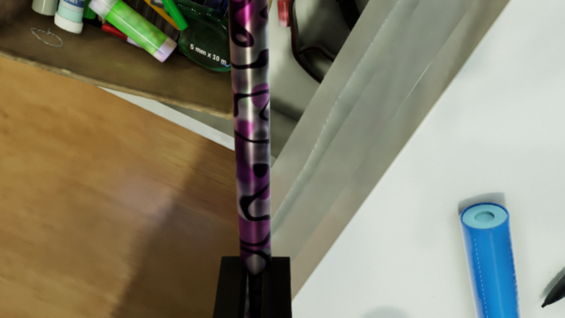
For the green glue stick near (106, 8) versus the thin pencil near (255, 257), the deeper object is the green glue stick.
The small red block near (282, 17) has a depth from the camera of 580 mm.
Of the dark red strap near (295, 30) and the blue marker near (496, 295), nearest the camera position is the blue marker.
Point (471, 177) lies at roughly 235 mm from the camera.
